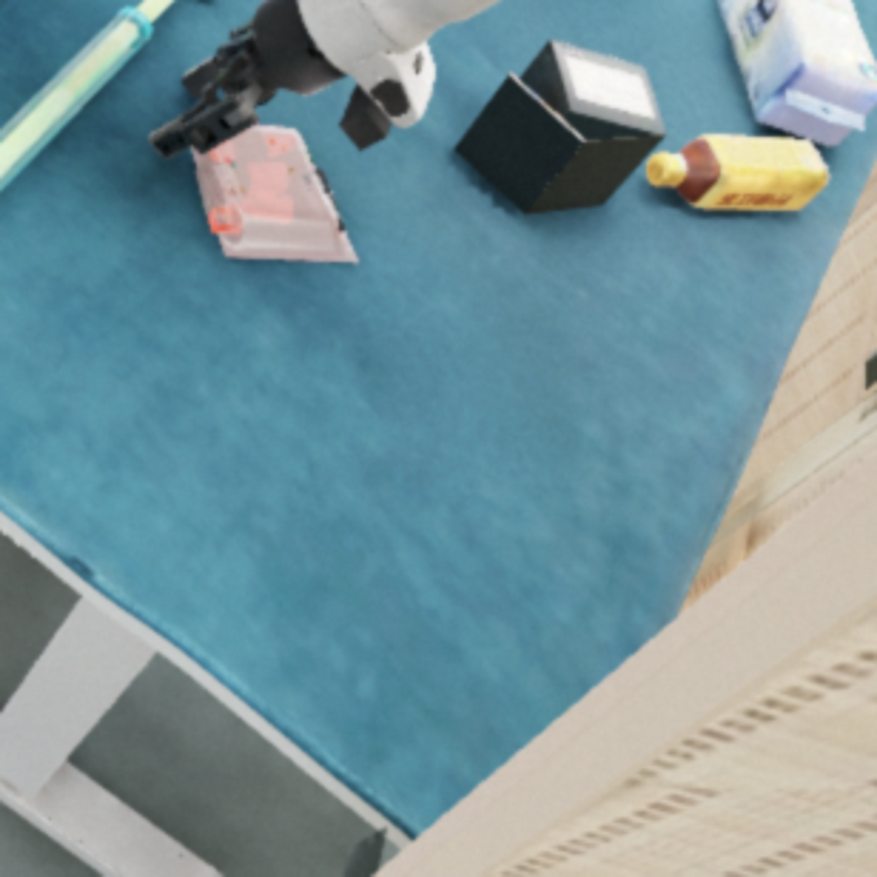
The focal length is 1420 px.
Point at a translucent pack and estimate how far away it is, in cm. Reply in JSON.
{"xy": [249, 172], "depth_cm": 109.8}
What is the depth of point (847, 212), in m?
1.471
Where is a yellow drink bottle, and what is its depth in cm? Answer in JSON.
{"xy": [710, 183], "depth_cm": 132.0}
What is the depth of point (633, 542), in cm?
108.8
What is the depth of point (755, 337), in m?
1.291
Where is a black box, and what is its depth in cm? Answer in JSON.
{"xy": [539, 146], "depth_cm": 119.5}
